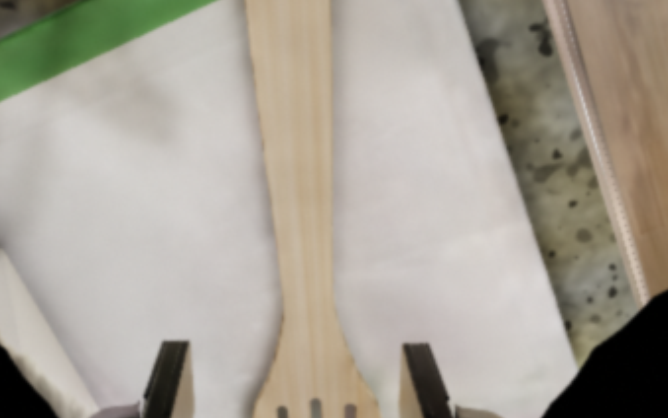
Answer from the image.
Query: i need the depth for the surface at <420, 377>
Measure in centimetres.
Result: 17.0
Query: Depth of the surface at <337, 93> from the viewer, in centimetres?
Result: 24.6
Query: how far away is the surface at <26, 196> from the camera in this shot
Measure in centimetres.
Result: 26.2
